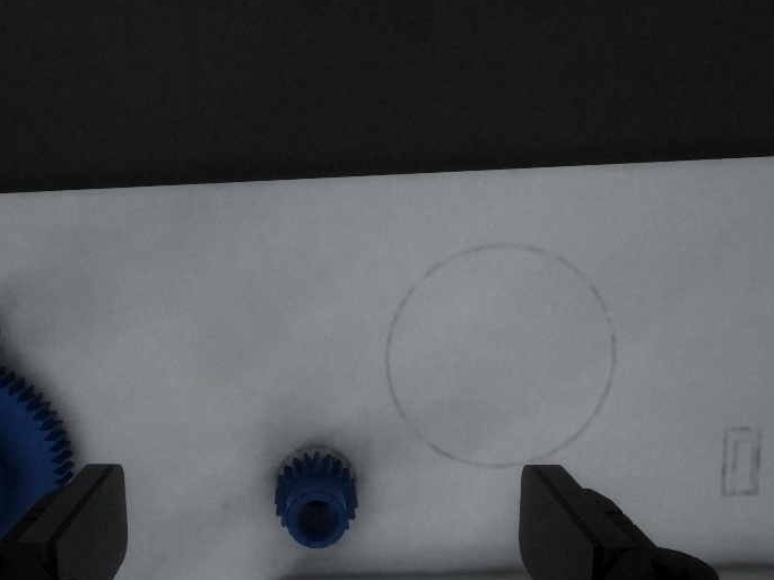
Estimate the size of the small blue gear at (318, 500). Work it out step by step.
Physical span ≈ 2.4 cm
Edges: (284, 466), (347, 530)
Span in the image = √((347 − 284)² + (530 − 466)²) = 90 px
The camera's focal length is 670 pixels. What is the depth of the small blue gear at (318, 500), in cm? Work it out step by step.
Depth = focal length × physical span / span in the image = 670 × 2.4 / 90 = 17.9 cm
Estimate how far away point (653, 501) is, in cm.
18.6
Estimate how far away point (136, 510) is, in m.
0.191
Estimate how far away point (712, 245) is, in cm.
17.6
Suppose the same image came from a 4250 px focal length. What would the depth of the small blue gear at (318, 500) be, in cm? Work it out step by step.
Depth = focal length × physical span / span in the image = 4250 × 2.4 / 90 = 113.3 cm
